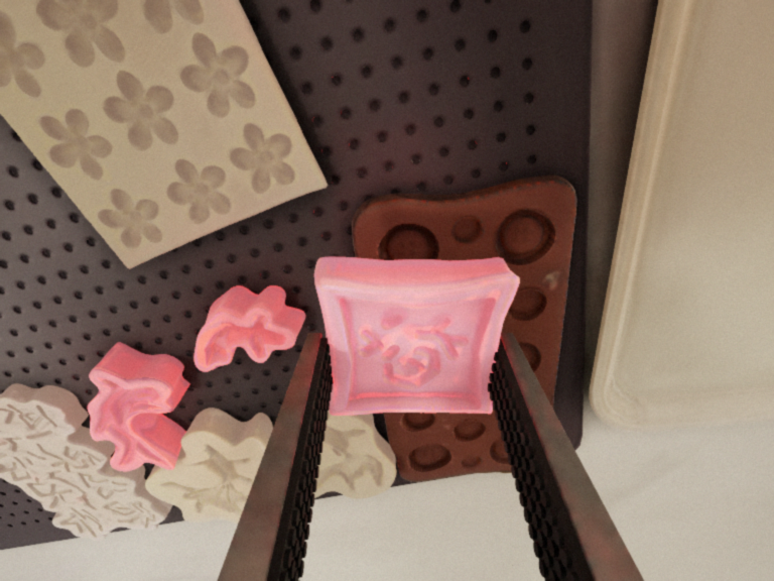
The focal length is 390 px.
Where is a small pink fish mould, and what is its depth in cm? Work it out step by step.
Location: (248, 312)
Endpoints: (241, 286), (253, 360)
Apparent size = √((253 - 241)² + (360 - 286)²) = 75 px
Physical size ≈ 4.0 cm
Distance = focal length · physical size / apparent size = 390 · 4.0 / 75 = 20.8 cm
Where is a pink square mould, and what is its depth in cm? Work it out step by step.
Location: (409, 363)
Endpoints: (325, 336), (500, 336)
Apparent size = 500 - 325 = 175 px
Physical size ≈ 5.6 cm
Distance = focal length · physical size / apparent size = 390 · 5.6 / 175 = 12.5 cm
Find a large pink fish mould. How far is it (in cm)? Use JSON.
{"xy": [142, 397], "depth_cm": 22.4}
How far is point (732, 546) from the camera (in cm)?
35.6
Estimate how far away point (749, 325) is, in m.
0.227
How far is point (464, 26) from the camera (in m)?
0.153
